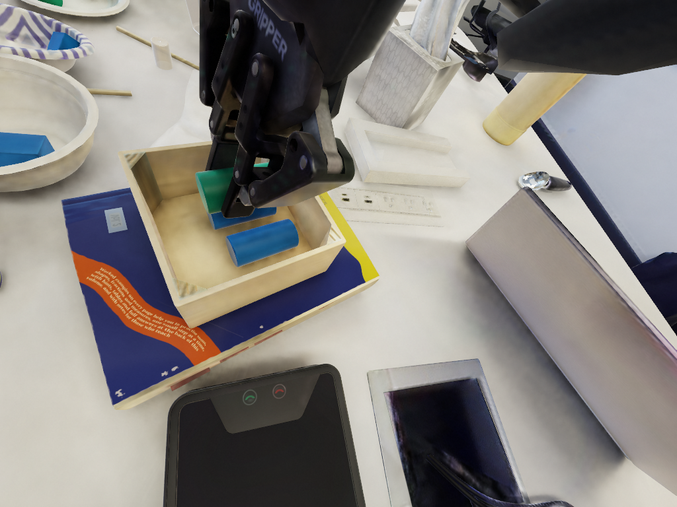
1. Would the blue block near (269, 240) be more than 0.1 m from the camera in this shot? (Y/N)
Y
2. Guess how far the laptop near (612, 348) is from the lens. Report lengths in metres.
0.232 m
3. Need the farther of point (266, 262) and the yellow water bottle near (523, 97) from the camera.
The yellow water bottle near (523, 97)
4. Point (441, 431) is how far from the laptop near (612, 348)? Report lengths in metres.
0.176 m
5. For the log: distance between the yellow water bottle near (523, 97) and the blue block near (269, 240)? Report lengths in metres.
0.658 m
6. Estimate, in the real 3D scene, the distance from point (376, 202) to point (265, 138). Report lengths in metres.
0.290 m
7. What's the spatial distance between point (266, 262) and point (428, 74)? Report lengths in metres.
0.394 m
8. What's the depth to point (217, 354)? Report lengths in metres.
0.210 m
